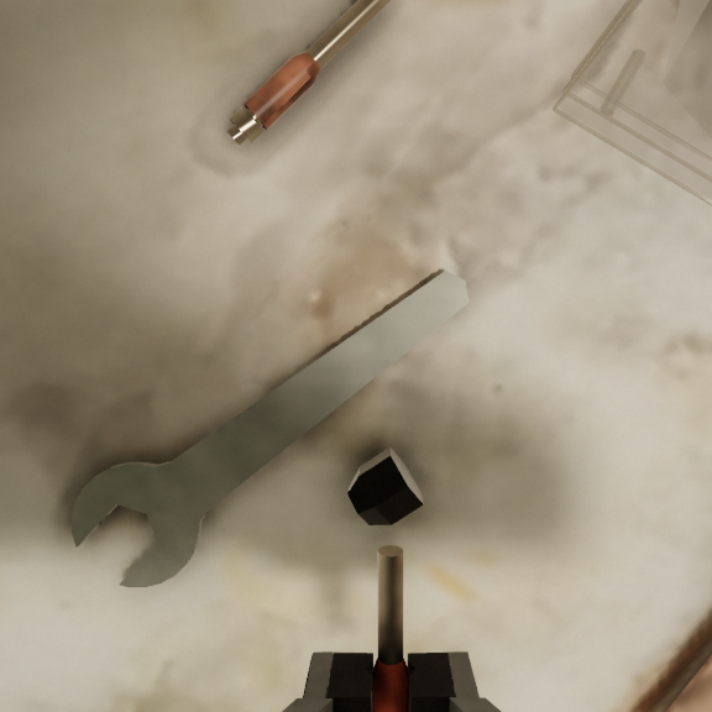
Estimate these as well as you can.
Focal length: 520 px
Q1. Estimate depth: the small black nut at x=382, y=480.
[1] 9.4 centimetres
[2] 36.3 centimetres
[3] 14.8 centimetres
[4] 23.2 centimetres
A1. [3] 14.8 centimetres

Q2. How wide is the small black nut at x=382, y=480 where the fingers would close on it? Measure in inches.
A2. 0.8 inches

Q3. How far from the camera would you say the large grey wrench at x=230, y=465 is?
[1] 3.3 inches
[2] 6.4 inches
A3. [2] 6.4 inches

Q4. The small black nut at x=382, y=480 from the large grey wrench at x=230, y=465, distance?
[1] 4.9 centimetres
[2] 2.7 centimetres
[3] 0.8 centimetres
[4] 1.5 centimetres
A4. [1] 4.9 centimetres

